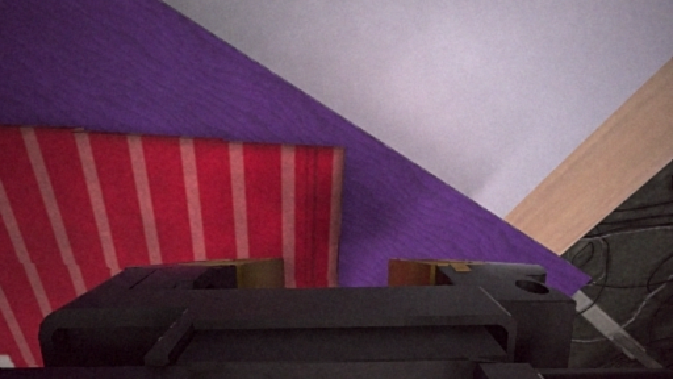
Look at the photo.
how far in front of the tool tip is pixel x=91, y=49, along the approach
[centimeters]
Roughly 1.2 centimeters ahead of the tips.
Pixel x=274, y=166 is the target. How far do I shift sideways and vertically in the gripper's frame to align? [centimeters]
Aligning the claw with pixel x=274, y=166 in the gripper frame takes 3.2 centimeters left and 5.0 centimeters up.
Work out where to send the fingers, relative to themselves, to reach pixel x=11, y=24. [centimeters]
Pixel x=11, y=24 is 14.7 centimeters left, 11.5 centimeters up and 1.1 centimeters forward.
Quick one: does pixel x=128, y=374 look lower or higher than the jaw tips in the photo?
Pixel x=128, y=374 is lower in the photo.
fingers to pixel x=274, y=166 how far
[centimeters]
Estimated at 6.2 centimeters.
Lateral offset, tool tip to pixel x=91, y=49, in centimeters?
Just about 11.4 centimeters left.
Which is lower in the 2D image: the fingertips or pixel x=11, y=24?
In the 2D image, the fingertips appear lower than pixel x=11, y=24.
